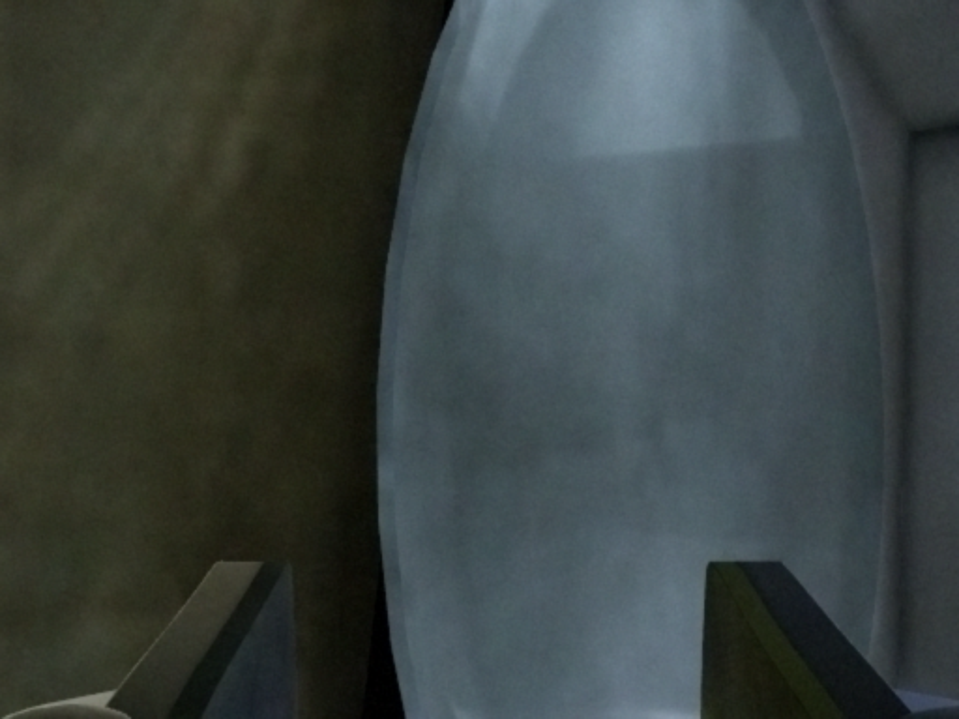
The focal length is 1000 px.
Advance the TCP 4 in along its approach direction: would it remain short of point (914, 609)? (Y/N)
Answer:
Y.
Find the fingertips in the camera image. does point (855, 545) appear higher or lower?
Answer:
Higher.
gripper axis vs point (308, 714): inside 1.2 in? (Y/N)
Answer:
N.
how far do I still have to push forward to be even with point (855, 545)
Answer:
19.3 cm.
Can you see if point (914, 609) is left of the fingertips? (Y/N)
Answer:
N.
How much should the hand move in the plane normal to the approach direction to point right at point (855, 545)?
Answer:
Right 11.2 cm / down 4.7 cm.
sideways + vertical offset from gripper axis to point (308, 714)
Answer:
Left 3.5 cm / down 4.4 cm.
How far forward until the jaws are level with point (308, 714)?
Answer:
7.8 cm.
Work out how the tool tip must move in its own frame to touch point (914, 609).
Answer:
Right 15.7 cm / down 8.8 cm / forward 25.1 cm.
